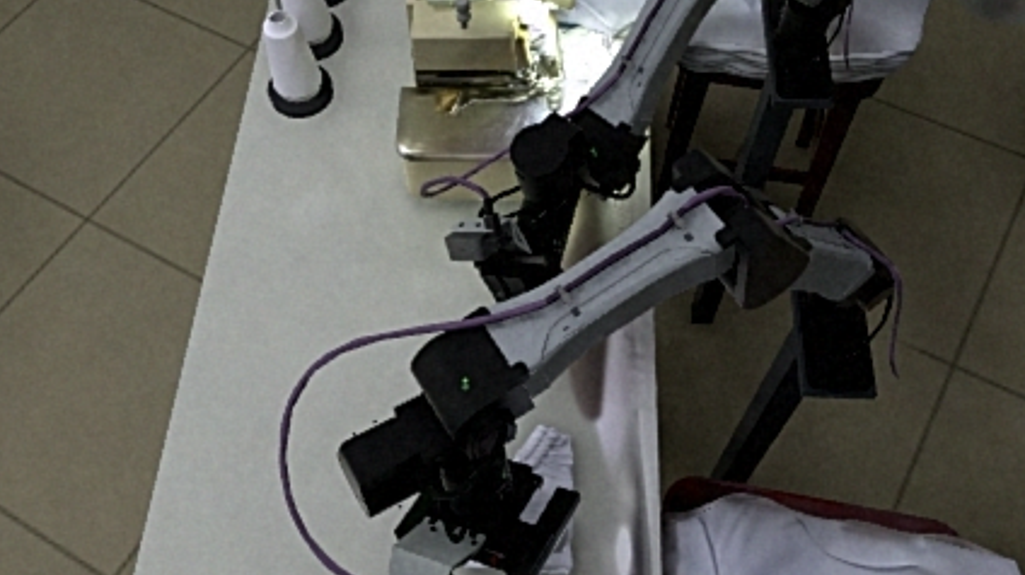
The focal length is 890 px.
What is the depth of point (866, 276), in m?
0.860
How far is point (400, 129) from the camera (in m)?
1.027
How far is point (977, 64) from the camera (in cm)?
216.3
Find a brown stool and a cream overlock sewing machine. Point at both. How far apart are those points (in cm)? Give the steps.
Brown stool: at (830, 124), depth ≈ 164.1 cm
Cream overlock sewing machine: at (470, 25), depth ≈ 96.0 cm
Offset in the image plane ≈ 64.1 cm
Depth offset = 164.1 - 96.0 = 68.1 cm
Distance = sqrt(offset in the image plane^2 + depth offset^2) = sqrt(64.1^2 + 68.1^2) = 93.5 cm
